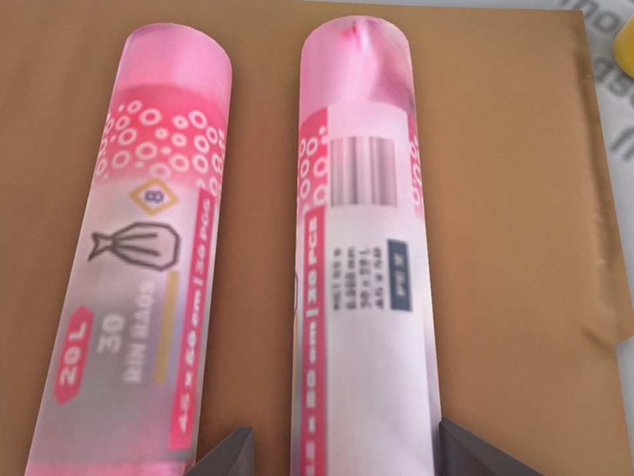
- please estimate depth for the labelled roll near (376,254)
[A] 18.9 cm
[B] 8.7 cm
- B
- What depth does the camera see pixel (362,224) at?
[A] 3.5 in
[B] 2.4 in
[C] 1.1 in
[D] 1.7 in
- A
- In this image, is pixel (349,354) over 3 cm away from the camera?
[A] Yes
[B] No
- A
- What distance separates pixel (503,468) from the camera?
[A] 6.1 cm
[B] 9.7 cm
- A
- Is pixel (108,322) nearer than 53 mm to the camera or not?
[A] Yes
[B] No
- B
